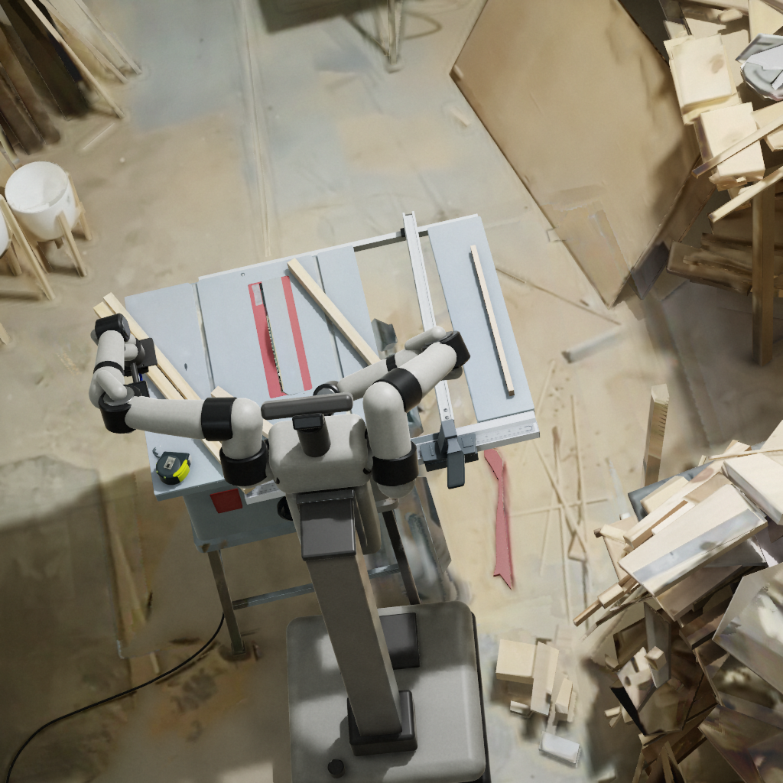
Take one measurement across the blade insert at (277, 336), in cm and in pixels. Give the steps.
Real span ≈ 10.2 cm
Endpoints: (258, 341), (301, 332)
Span in pixels = sqrt((301 - 258)^2 + (341 - 332)^2) = 44 px
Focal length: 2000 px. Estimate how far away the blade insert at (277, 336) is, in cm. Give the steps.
Distance = focal length * real span / span in pixels = 2000 * 10.2 / 44 = 463.6 cm
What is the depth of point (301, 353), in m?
4.651
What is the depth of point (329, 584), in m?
4.098
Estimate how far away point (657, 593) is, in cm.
400.9
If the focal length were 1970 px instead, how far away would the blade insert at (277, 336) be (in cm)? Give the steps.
Distance = focal length * real span / span in pixels = 1970 * 10.2 / 44 = 456.7 cm
